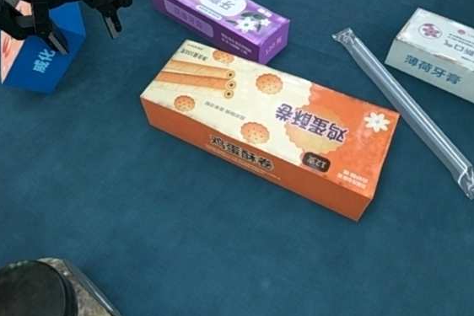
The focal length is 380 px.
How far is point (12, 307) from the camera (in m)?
0.221
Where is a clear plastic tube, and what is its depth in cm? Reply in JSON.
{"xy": [433, 133], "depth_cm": 36.2}
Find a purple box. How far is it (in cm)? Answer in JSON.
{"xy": [185, 5], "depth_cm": 46.6}
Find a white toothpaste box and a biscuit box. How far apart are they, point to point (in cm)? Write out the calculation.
White toothpaste box: pixel (445, 56), depth ≈ 37.9 cm
Biscuit box: pixel (207, 106), depth ≈ 35.5 cm
Offset in the image plane ≈ 24.5 cm
Depth offset = 37.9 - 35.5 = 2.4 cm
Straight-line distance = √(offset in the image plane² + depth offset²) = √(24.5² + 2.4²) = 24.6 cm
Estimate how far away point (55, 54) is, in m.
0.409
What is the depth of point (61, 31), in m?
0.389
